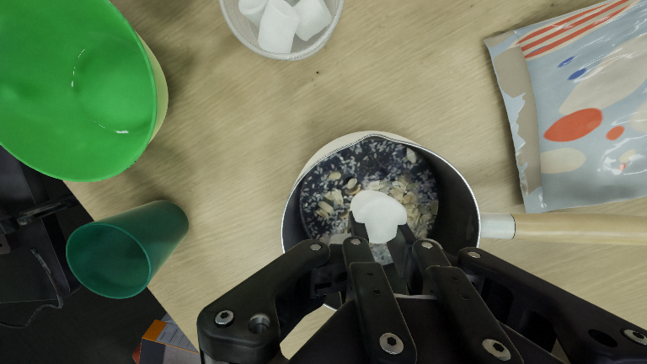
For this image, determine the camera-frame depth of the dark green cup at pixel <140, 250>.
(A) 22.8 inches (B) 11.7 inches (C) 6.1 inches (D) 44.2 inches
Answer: (B) 11.7 inches
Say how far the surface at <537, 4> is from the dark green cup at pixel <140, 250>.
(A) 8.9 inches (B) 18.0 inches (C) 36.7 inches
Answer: (B) 18.0 inches
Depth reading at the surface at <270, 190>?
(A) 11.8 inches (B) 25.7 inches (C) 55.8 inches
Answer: (A) 11.8 inches
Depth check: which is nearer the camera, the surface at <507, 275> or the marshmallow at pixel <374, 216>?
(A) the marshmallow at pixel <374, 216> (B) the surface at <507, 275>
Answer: (B) the surface at <507, 275>
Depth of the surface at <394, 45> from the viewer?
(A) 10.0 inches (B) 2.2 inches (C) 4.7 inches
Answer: (A) 10.0 inches
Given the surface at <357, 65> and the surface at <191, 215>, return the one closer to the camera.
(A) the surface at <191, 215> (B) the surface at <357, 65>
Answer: (B) the surface at <357, 65>
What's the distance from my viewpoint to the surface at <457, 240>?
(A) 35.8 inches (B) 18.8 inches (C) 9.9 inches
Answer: (C) 9.9 inches
